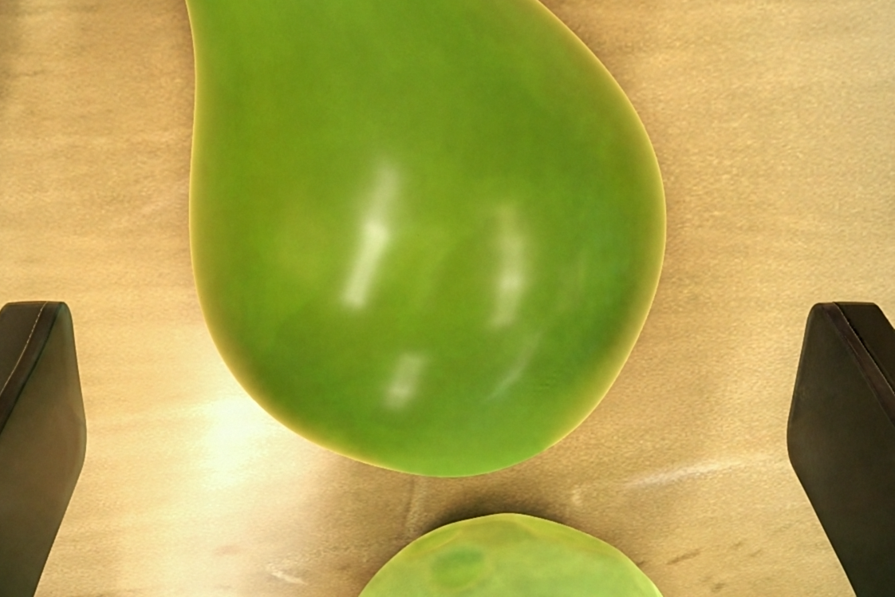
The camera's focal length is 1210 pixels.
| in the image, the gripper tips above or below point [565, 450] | above |
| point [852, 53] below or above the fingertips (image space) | above |
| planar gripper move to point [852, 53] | 67 mm to the right, 20 mm up |
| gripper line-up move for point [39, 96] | 61 mm to the left, 13 mm up |
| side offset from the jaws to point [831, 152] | 67 mm to the right |
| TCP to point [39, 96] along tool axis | 48 mm |
